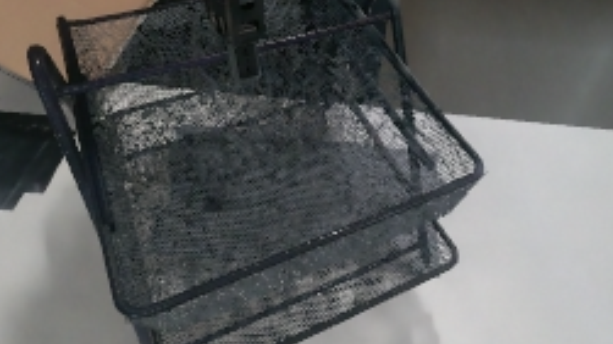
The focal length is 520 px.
**camera to the black mesh file tray @ x=96, y=159 longer than camera to the spot at pixel x=526, y=208? Answer yes or no.**
no

**Which is nearer to the camera, would you say: the spot at pixel x=96, y=257 or the spot at pixel x=54, y=91?**
It's the spot at pixel x=54, y=91.

**When you look at this photo, can you tell me which of the two, the spot at pixel x=465, y=303 or the spot at pixel x=62, y=162, is positioned farther away from the camera that took it?**
The spot at pixel x=62, y=162 is the farther one.

**How far from the camera would you say the spot at pixel x=391, y=311 is, in millimetres?**
Roughly 556 mm.

**Taking depth into account, what's the distance between the spot at pixel x=274, y=264 and the spot at pixel x=391, y=311, in millimetres?**
The distance is about 261 mm.

**Estimate the camera's range to the spot at pixel x=274, y=264. Answer in millimetres.**
The camera is 336 mm from the spot at pixel x=274, y=264.

**Using depth, how far is the spot at pixel x=54, y=91 from the black mesh file tray @ x=96, y=159, in millimetres?**
I get 55 mm.

